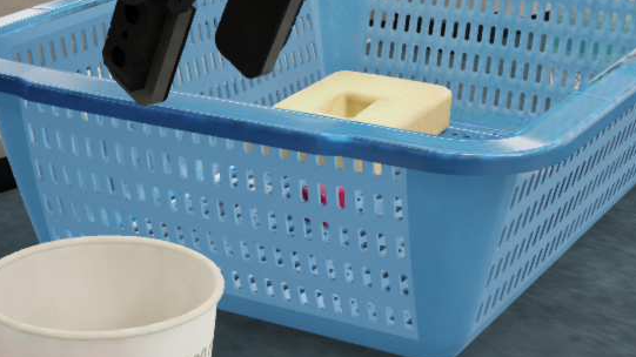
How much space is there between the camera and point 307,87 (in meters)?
0.819

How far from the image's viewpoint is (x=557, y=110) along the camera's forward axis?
0.535 m

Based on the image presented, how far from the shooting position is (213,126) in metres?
0.530

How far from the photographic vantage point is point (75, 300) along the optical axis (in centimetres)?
47.5

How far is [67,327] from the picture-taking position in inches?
18.74

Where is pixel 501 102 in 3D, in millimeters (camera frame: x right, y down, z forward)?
(98, -41, 822)

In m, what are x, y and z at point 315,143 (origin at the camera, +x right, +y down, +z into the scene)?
(-0.001, -0.012, 0.512)

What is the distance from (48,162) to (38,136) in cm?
1.2

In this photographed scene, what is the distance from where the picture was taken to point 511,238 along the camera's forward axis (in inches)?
22.23

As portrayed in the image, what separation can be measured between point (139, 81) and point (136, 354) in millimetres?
84

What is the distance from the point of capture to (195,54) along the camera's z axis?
2.463 ft

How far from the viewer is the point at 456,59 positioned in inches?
32.77

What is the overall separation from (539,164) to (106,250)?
0.143 meters

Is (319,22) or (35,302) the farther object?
(319,22)

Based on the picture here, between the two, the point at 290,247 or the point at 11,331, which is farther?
the point at 290,247

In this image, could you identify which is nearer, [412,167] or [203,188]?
[412,167]

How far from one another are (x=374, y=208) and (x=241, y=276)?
7.5cm

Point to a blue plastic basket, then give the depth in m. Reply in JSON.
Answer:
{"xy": [464, 250], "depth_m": 0.535}
